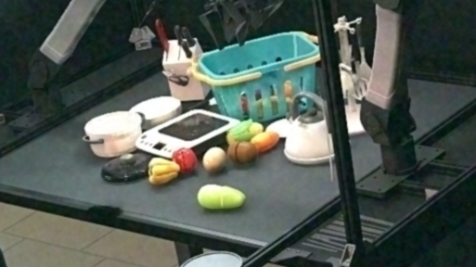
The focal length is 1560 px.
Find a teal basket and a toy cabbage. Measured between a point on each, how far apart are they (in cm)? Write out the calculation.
Teal basket: pixel (225, 86), depth ≈ 313.4 cm
Toy cabbage: pixel (207, 199), depth ≈ 283.7 cm
Gap across the image ≈ 23.1 cm
Depth gap = 313.4 - 283.7 = 29.7 cm
Distance = sqrt(gap across the image^2 + depth gap^2) = sqrt(23.1^2 + 29.7^2) = 37.6 cm
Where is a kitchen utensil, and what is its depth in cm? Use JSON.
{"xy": [362, 79], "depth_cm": 308.8}
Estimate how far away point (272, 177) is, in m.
2.953
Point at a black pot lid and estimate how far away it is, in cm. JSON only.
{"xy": [121, 169], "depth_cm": 305.3}
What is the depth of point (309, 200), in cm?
283.4
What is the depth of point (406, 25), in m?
2.687
